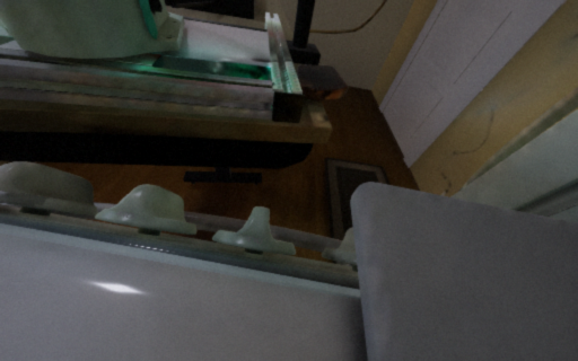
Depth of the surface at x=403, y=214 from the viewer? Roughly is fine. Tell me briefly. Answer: 6cm.
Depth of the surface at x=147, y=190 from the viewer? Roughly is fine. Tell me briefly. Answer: 10cm.
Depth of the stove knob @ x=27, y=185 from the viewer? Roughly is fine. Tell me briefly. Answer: 10cm.
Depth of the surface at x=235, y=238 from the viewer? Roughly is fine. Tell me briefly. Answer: 10cm.
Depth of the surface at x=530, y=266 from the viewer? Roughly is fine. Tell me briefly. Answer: 6cm.
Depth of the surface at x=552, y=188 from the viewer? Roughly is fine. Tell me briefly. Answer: 21cm.
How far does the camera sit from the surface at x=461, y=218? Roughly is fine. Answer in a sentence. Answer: The depth is 7cm.
